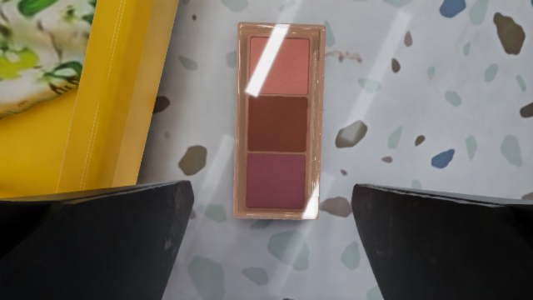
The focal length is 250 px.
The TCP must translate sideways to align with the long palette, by 0.4 inches to the right.
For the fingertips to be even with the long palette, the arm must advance 1.7 inches.
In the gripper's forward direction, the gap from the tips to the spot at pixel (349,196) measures 1.0 inches.
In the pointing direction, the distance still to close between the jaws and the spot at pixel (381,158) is 1.5 inches.
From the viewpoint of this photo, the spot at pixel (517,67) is 5.7 inches away.
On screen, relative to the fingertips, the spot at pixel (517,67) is higher.
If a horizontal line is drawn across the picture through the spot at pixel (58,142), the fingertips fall below it.
